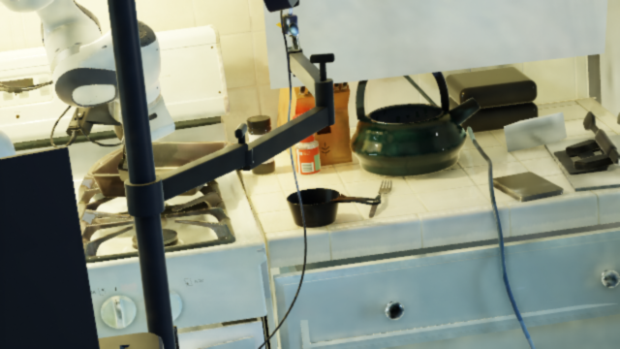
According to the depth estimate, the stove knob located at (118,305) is 2.5 m from the camera.
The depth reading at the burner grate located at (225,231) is 2.6 m.
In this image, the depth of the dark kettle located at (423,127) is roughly 2.8 m.
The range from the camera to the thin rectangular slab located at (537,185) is 2.7 m.
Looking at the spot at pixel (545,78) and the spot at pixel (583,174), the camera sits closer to the spot at pixel (583,174).
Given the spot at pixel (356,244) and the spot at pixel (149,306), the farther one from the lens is the spot at pixel (356,244).
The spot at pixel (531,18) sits 2.9 m from the camera.
